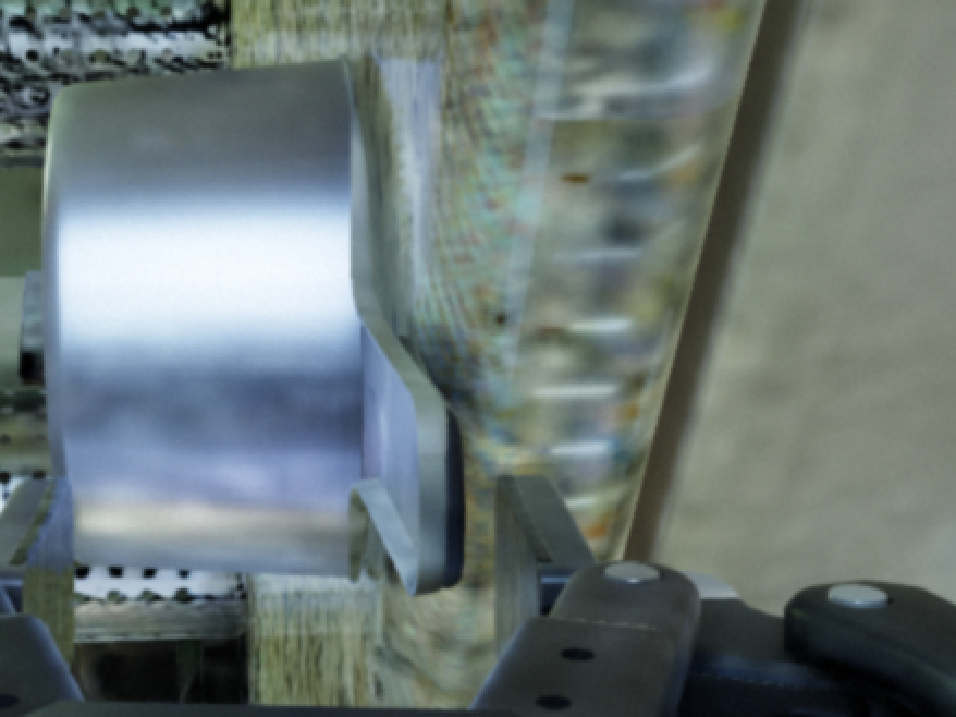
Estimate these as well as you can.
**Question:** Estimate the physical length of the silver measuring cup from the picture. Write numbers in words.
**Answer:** seventy-eight millimetres

